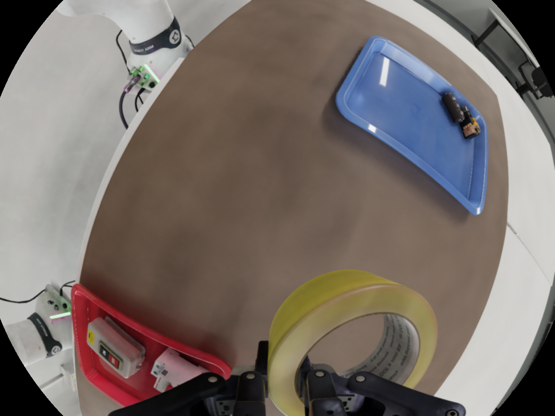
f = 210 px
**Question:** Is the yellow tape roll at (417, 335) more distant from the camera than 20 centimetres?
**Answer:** no

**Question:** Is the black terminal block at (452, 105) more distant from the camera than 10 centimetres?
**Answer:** yes

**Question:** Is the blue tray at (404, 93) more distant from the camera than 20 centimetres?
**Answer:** yes

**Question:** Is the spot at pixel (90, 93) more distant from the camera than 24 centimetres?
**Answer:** yes

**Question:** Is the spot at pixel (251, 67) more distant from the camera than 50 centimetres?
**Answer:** no

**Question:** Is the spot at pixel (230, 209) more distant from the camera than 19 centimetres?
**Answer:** yes

